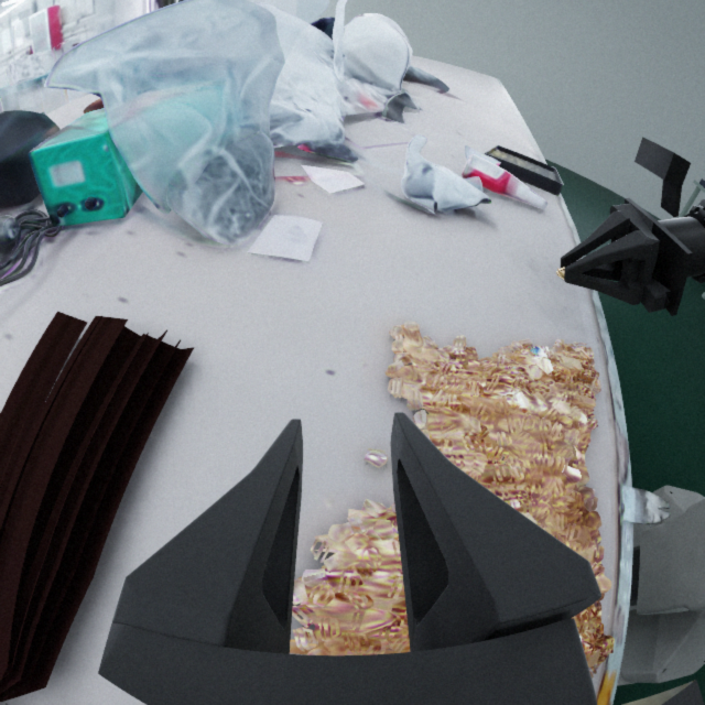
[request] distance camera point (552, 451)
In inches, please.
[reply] 7.9 inches.
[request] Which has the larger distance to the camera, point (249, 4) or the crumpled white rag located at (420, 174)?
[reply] The crumpled white rag located at (420, 174).
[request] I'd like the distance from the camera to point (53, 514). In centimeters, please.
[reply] 12.9 centimeters.
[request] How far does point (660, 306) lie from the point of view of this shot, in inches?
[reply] 9.1 inches.
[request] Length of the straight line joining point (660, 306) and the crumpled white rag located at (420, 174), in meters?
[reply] 0.272 meters.
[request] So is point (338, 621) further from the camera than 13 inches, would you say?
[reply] No.
